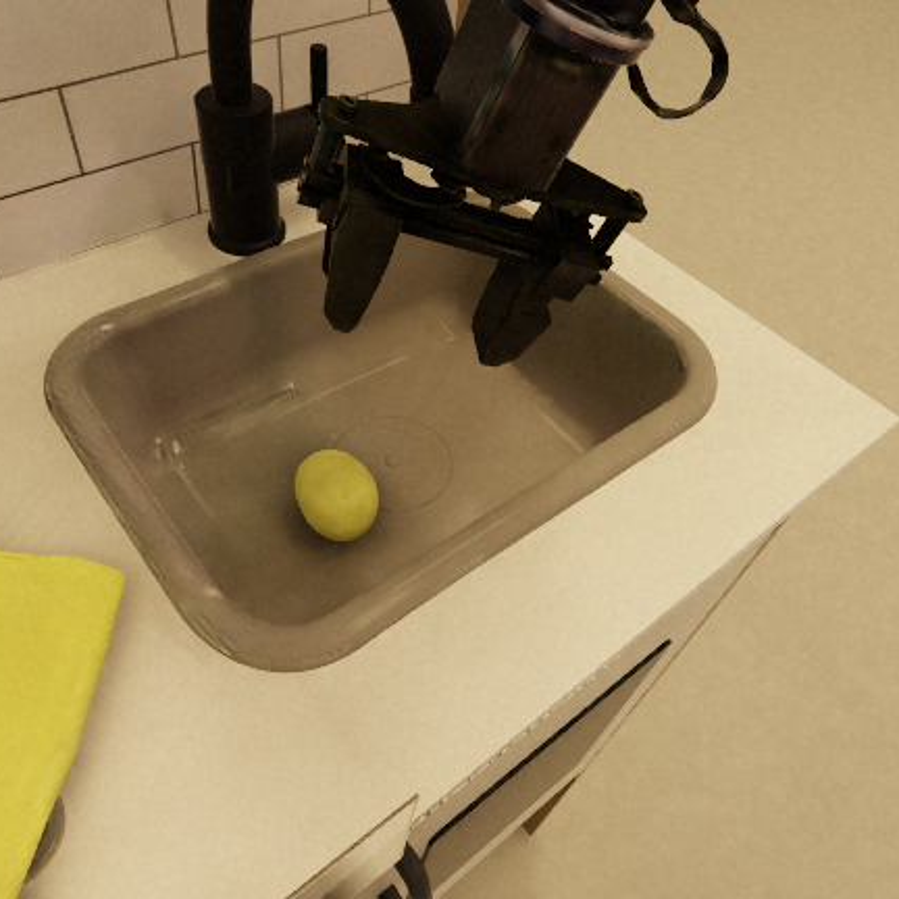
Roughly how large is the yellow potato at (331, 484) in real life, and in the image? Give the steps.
True size ≈ 4.0 cm
Opposite edges: (316, 453), (357, 536)
Apparent size = √((357 - 316)² + (536 - 453)²) = 93 px
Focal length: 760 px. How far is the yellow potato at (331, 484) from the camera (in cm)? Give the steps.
Distance = focal length × true size / apparent size = 760 × 4.0 / 93 = 32.7 cm
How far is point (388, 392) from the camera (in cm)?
39.3
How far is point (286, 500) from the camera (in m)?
0.34
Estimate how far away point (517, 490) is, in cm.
35.8
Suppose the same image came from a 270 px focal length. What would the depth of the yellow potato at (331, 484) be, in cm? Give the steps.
Distance = focal length × true size / apparent size = 270 × 4.0 / 93 = 11.6 cm
